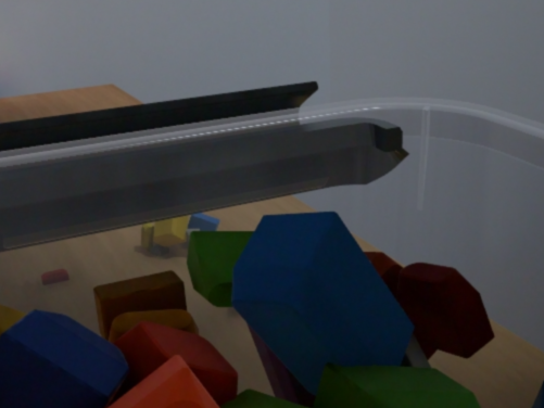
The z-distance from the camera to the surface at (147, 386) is 4.3 inches.
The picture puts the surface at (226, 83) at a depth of 37.1 inches.
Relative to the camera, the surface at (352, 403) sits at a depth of 5.1 inches.
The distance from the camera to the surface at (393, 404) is 5.0 inches.
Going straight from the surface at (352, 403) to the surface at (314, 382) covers 0.8 inches.
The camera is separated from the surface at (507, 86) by 47.0 inches.
